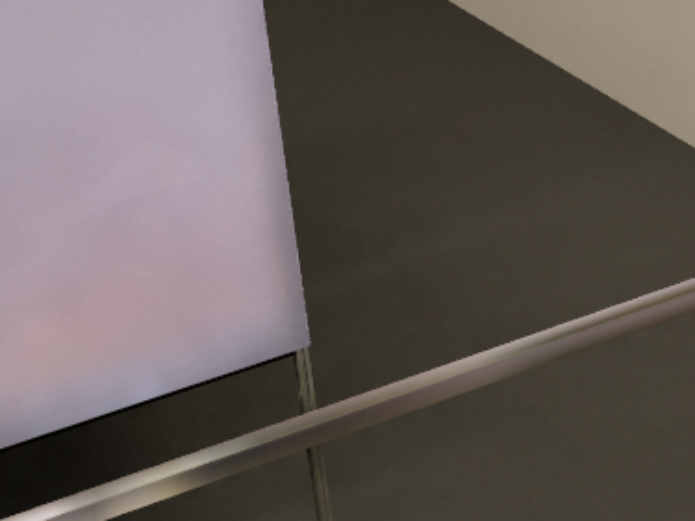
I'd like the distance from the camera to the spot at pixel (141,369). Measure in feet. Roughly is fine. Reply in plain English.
Roughly 12 feet from the viewpoint.
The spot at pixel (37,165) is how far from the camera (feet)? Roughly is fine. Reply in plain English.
Depth: 11 feet.
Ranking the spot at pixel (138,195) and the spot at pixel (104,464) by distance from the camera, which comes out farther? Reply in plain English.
The spot at pixel (104,464), it's more distant.
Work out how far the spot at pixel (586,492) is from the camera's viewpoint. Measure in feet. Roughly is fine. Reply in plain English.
The depth is 15 feet.
